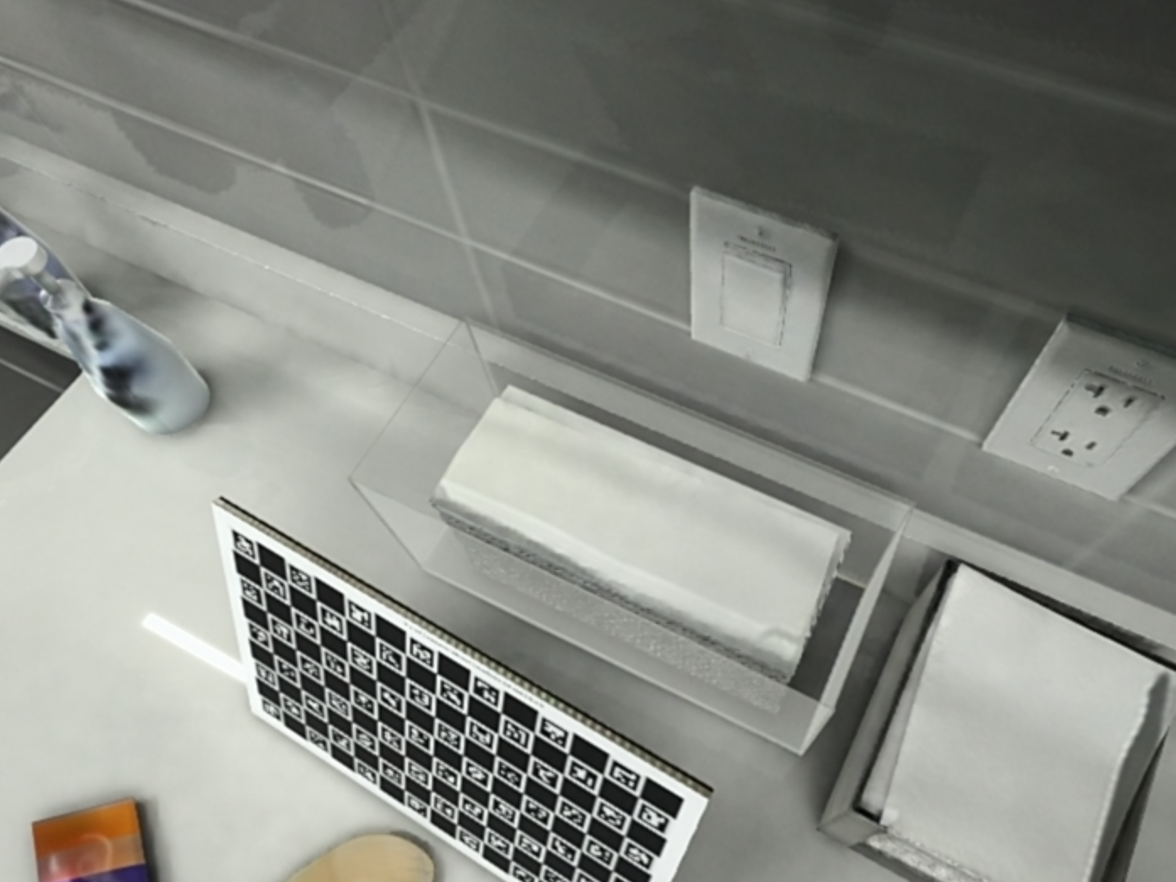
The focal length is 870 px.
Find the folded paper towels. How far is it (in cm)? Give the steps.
Pixel: (682, 559)
Edges: (460, 448), (816, 603)
Apparent span = √((816 - 460)² + (603 - 448)²) = 388 px
Actual span ≈ 23.7 cm
Distance from the camera = focal length × actual span / apparent span = 870 × 23.7 / 388 = 53.1 cm
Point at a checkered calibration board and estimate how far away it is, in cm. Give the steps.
Pixel: (345, 660)
Edges: (232, 614), (673, 876)
Apparent span = √((673 - 232)² + (876 - 614)²) = 513 px
Actual span ≈ 30.6 cm
Distance from the camera = focal length × actual span / apparent span = 870 × 30.6 / 513 = 51.9 cm
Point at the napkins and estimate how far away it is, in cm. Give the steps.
Pixel: (992, 724)
Edges: (966, 871), (1075, 624)
Apparent span = √((1075 - 966)² + (871 - 624)²) = 270 px
Actual span ≈ 14.9 cm
Distance from the camera = focal length × actual span / apparent span = 870 × 14.9 / 270 = 48.0 cm
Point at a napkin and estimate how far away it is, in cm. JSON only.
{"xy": [891, 754], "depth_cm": 49.2}
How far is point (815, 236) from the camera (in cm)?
38.0
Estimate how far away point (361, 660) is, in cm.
48.6
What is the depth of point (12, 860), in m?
0.565
